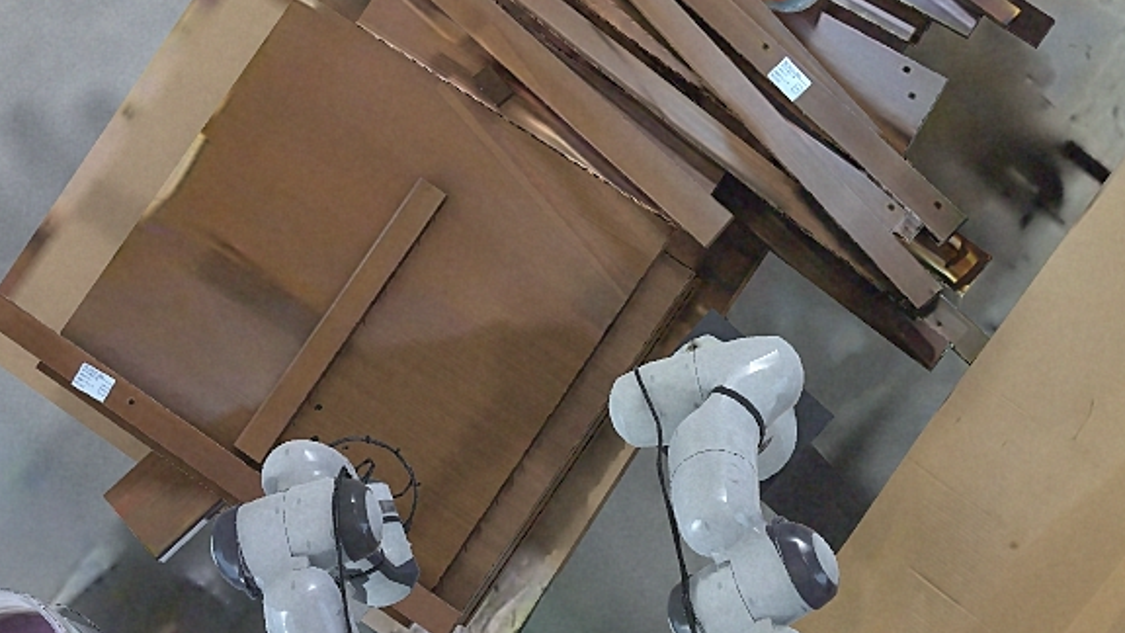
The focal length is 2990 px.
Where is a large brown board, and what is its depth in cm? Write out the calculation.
Position in the image: (280, 141)
Edge pixels: (181, 159), (556, 411)
Span in the image = sqrt((556 - 181)^2 + (411 - 159)^2) = 452 px
True span ≈ 73.1 cm
Distance from the camera = focal length * true span / span in the image = 2990 * 73.1 / 452 = 483.6 cm
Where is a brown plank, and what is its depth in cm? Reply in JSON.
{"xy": [686, 122], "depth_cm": 454.7}
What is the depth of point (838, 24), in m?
4.691
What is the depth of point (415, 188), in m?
4.599
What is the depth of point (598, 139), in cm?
456.4
